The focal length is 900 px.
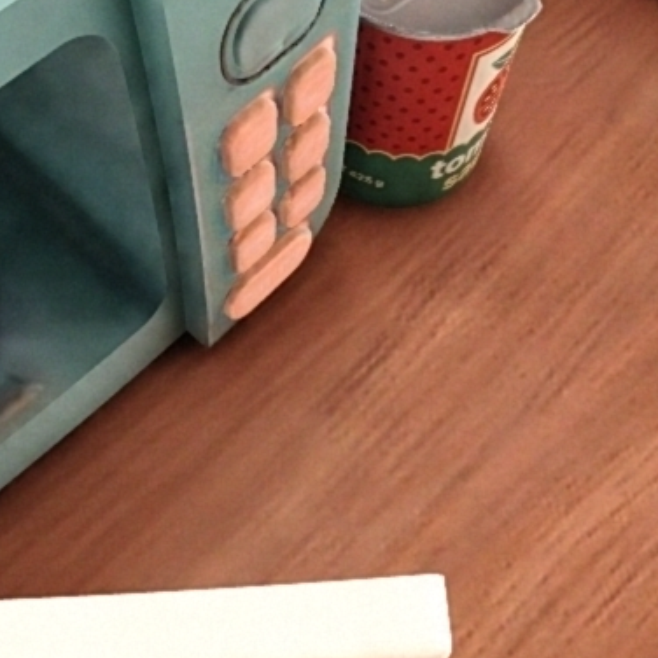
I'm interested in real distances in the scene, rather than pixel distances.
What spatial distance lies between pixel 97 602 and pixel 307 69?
5.70 inches

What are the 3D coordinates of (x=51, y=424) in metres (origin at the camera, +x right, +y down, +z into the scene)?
(-0.081, 0.028, 0.258)

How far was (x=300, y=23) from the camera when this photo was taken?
197mm

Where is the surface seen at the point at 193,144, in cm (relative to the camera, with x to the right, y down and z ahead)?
(-3.0, -4.1, 19.7)

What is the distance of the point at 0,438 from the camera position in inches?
9.58

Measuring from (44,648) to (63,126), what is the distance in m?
0.162

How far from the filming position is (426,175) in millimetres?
301

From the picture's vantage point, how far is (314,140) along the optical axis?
23.9cm

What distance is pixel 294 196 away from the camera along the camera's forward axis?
0.829ft

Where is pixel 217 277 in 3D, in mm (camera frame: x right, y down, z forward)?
(-32, -15, 253)

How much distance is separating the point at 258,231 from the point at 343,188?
0.074 metres

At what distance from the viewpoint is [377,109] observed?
0.272 m

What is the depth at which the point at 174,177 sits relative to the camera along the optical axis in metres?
0.215

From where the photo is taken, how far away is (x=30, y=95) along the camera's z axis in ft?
0.767

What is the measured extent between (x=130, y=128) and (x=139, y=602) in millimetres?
124

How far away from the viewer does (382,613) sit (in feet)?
0.348
